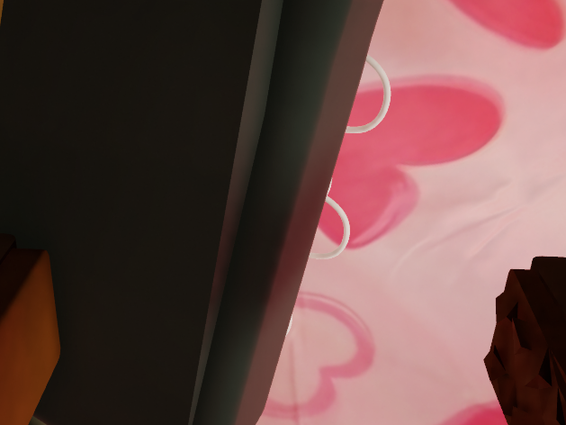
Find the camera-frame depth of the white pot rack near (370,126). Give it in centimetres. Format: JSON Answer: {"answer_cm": 44.9}
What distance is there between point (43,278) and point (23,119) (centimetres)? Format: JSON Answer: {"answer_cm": 1.4}
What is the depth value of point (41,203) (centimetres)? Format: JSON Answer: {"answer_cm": 6.2}
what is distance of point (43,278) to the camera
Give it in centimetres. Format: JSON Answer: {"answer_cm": 6.2}
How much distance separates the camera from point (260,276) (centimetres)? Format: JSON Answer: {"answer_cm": 6.1}
